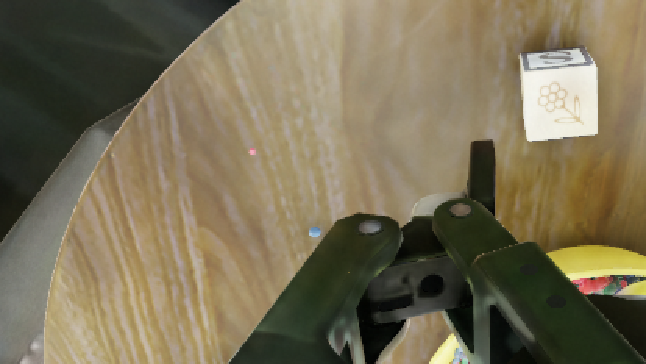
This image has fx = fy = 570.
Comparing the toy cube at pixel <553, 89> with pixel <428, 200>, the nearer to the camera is pixel <428, 200>.
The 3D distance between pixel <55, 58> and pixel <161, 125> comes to one hundred thirty-two centimetres.
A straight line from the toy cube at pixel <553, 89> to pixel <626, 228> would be ten centimetres long.
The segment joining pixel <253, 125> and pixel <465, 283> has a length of nineteen centimetres.
